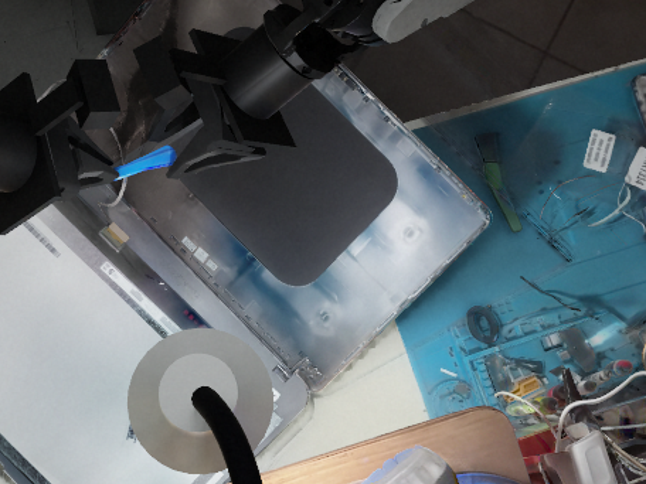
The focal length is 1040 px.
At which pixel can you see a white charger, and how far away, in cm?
(574, 463), 83.0 cm

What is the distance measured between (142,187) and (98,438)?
0.244 metres

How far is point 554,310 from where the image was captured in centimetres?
103.8

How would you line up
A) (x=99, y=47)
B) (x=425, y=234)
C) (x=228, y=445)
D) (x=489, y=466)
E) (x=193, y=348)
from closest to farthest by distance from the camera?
(x=228, y=445) → (x=193, y=348) → (x=489, y=466) → (x=425, y=234) → (x=99, y=47)

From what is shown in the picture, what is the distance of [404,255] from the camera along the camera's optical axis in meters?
0.958

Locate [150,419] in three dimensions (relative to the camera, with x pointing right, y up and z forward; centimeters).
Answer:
(-9.0, -9.3, 54.3)

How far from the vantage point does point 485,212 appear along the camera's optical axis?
36.81 inches

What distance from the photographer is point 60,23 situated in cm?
172.4

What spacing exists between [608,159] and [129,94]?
1.579 feet

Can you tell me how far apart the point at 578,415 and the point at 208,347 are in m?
0.403

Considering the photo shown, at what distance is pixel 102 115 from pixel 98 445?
14.46 inches

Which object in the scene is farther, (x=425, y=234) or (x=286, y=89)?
(x=425, y=234)

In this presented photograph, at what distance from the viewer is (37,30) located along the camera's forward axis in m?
1.718

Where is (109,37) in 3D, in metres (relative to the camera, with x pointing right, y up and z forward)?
(-0.353, 0.339, 1.730)

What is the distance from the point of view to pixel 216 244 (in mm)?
1003

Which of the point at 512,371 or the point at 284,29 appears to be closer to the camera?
the point at 284,29

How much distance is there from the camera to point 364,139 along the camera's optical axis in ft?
3.132

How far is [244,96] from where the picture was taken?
781mm
